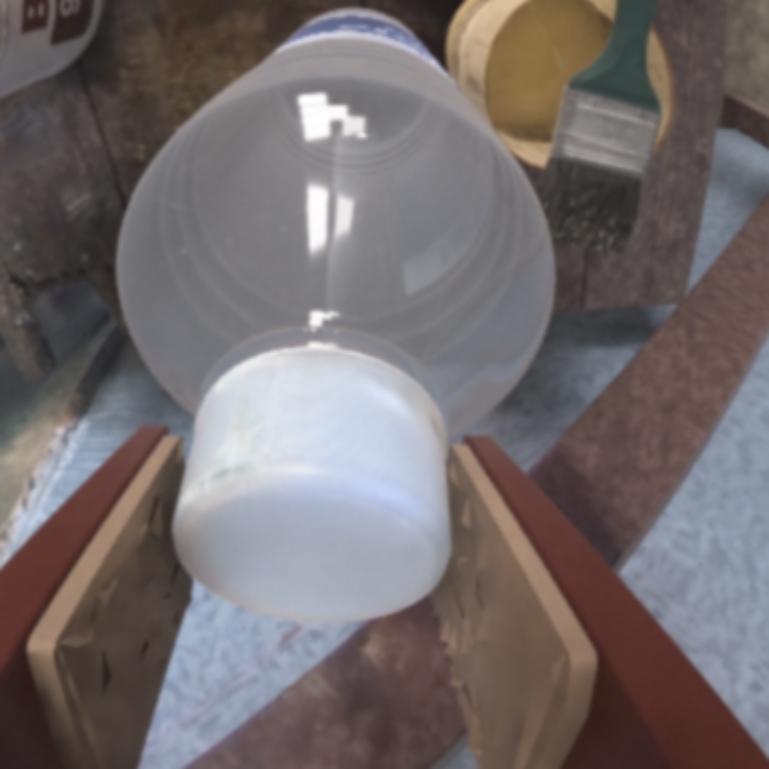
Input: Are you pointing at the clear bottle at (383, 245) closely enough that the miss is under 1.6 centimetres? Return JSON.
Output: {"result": false}
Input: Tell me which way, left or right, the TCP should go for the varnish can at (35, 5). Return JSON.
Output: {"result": "left"}
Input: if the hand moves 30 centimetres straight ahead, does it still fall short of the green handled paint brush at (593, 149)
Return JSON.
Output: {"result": false}
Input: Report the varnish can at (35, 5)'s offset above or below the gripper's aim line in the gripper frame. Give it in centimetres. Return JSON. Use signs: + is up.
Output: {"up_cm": 15.9}
